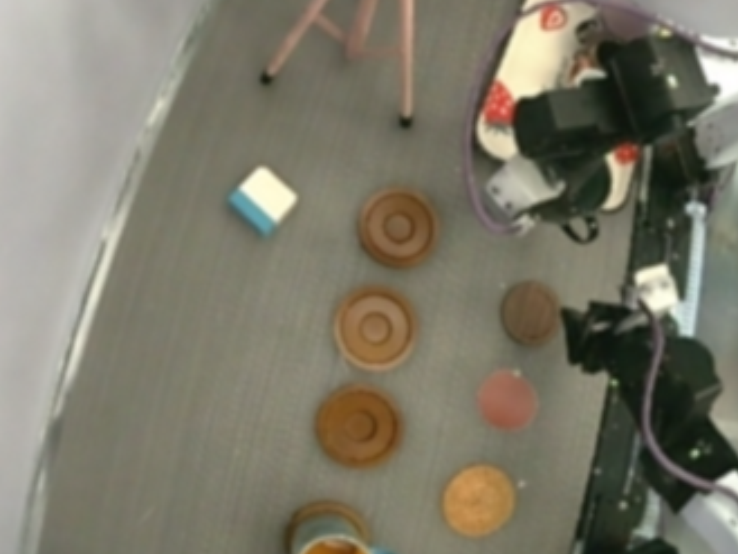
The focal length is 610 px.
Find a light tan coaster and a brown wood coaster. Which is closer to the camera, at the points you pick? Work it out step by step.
Light tan coaster: at (478, 496), depth ≈ 73.0 cm
Brown wood coaster: at (402, 238), depth ≈ 80.5 cm
Compare the depths: 73.0 < 80.5
Answer: light tan coaster
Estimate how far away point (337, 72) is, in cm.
85.4
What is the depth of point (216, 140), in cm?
78.2
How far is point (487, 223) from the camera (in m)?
0.531
